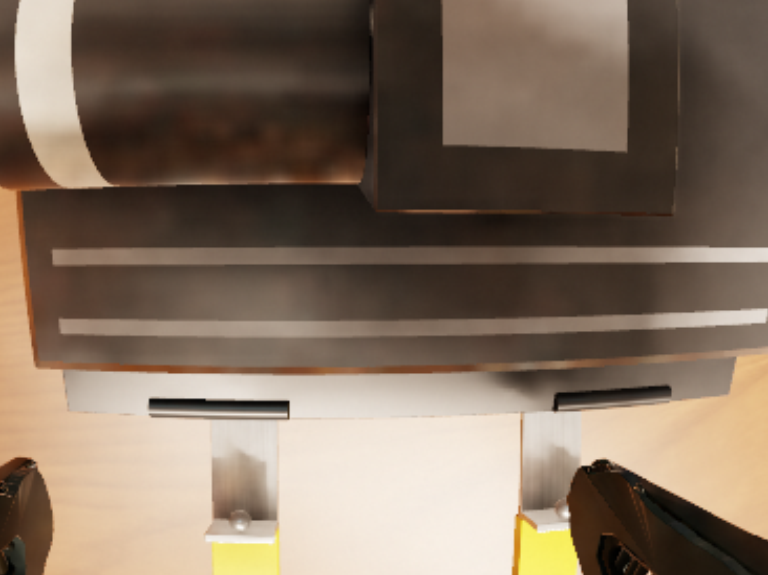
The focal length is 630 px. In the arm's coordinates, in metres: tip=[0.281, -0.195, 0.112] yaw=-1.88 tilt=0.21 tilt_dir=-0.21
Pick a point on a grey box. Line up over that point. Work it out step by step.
Grey box: pixel (254, 573)
Where the gripper would land: (320, 307)
Error right in the image ≈ -0.015 m
Error up in the image ≈ -0.048 m
Image right, in the arm's axes = (cos(yaw), sin(yaw)) = (cos(-1.88), sin(-1.88)) = (-0.304, -0.953)
Image up, in the arm's axes = (-sin(yaw), cos(yaw)) = (0.953, -0.304)
Move = error right × image right + error up × image up = -0.015 × (-0.304, -0.953) + (-0.048) × (0.953, -0.304) = (-0.041, 0.029) m
Goal = tip + move = (0.281, -0.195) + (-0.041, 0.029) = (0.240, -0.166) m
Length of the move = √((-0.041)² + 0.029²) = 0.050 m
Lined up already (within 0.02 m)? 0.050 ≥ 0.02, so no
